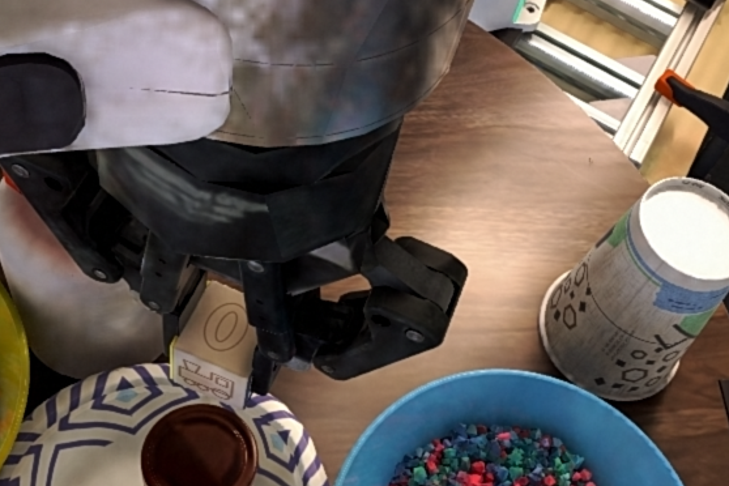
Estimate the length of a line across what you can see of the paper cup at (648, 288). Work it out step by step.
Physical span ≈ 7.1 cm
Endpoints: (599, 239), (696, 335)
Span in pixels = √((696 − 599)² + (335 − 239)²) = 136 px
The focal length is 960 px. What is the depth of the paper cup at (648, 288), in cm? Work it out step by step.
Distance = focal length × physical span ÷ span in pixels = 960 × 7.1 ÷ 136 = 50.1 cm
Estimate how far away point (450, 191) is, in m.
0.593
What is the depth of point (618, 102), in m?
0.966
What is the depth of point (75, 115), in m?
0.160
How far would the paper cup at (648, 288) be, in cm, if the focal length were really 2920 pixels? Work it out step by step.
Distance = focal length × physical span ÷ span in pixels = 2920 × 7.1 ÷ 136 = 152.4 cm
